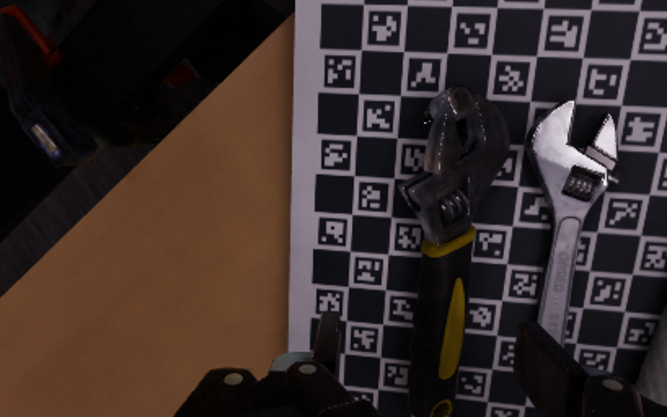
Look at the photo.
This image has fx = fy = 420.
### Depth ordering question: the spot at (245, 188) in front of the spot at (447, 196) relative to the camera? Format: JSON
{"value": false}

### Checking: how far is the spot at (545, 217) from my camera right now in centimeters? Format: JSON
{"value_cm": 20.4}

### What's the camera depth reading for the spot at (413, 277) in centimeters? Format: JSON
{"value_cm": 22.0}

